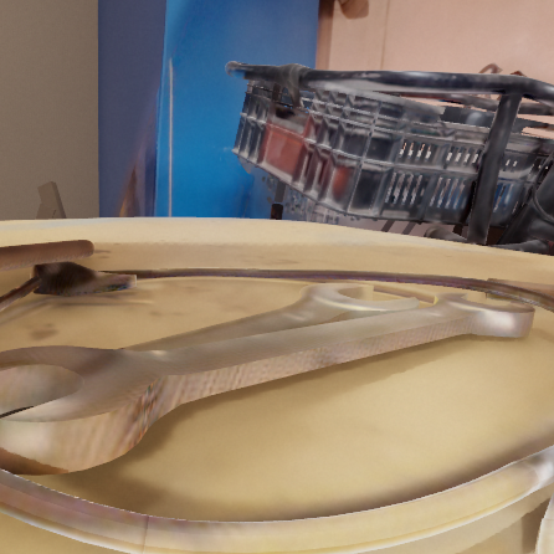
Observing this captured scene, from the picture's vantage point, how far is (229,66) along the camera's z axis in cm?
88.0

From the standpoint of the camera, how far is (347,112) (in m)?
0.675

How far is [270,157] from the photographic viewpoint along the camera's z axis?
860 mm

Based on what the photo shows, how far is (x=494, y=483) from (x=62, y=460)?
0.037m

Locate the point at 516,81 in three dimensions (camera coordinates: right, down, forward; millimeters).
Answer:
(276, -239, 670)

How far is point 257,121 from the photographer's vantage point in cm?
87.6

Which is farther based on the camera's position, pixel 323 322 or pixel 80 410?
pixel 323 322

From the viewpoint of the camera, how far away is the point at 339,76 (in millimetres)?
672

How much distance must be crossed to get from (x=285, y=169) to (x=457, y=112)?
0.564m

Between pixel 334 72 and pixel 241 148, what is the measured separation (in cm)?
28.9

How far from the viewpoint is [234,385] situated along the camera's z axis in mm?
64

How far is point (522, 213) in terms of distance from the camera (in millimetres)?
799

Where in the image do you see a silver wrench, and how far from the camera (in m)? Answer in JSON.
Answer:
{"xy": [124, 398], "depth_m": 0.048}

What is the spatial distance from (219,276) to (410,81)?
1.789 feet

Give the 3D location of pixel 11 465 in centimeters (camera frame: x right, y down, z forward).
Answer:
(-2.3, 1.6, 4.1)

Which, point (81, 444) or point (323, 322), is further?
point (323, 322)

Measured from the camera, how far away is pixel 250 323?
0.093 metres
